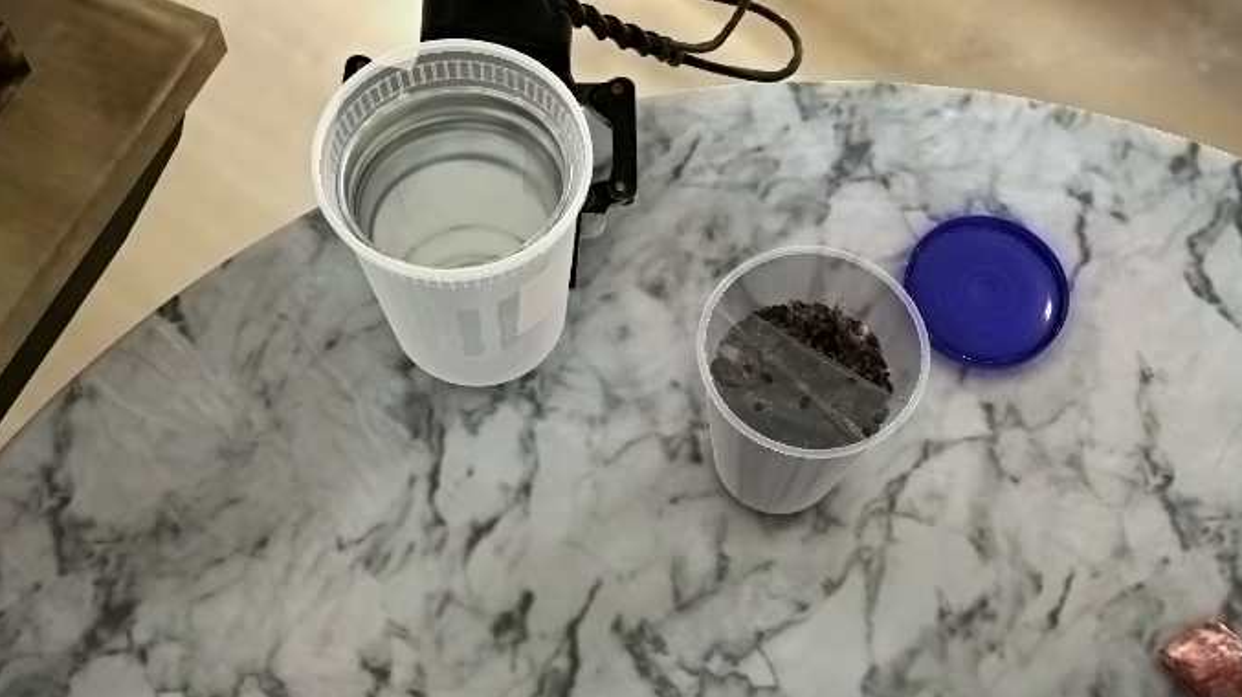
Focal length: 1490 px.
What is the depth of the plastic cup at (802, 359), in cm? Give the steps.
Real size ≈ 10.8 cm
Edge pixels: (711, 444), (891, 279)
Apparent size = √((891 - 711)² + (444 - 279)²) = 244 px
Distance = focal length × real size / apparent size = 1490 × 10.8 / 244 = 66.0 cm
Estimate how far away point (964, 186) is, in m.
0.806
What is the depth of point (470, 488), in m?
0.722
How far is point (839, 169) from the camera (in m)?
0.805
